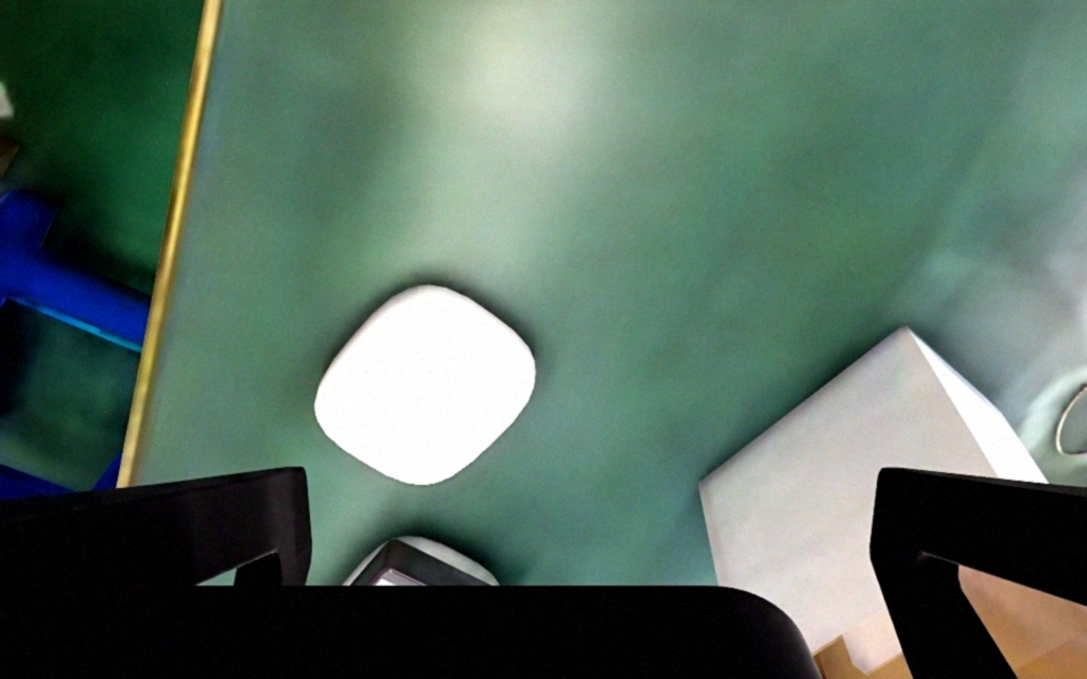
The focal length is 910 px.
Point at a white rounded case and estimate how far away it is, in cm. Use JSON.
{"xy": [438, 398], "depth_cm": 32.8}
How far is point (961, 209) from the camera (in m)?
0.310
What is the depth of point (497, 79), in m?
0.288
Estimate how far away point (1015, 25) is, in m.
0.278
